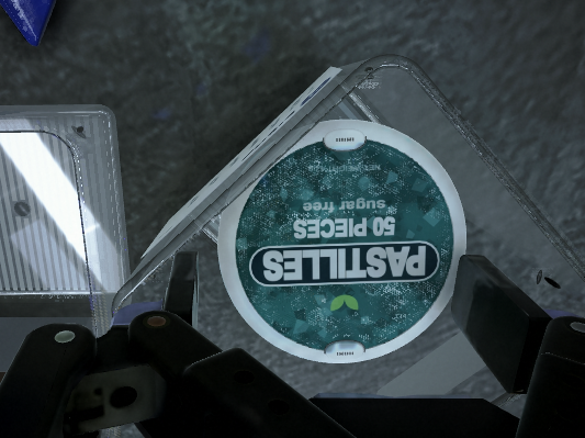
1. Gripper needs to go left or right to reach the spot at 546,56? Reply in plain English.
Going by the photo, right.
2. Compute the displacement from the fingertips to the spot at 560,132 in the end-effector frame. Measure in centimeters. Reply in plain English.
I'd say 9.4 cm right, 3.5 cm up and 4.2 cm forward.
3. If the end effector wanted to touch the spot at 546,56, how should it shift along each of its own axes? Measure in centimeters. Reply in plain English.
The fingertips will meet the spot at 546,56 after a gripper-frame move of 8.3 cm right, 6.2 cm up and 4.2 cm forward.
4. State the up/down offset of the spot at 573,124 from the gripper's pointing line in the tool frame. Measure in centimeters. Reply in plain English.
About 3.8 cm up.
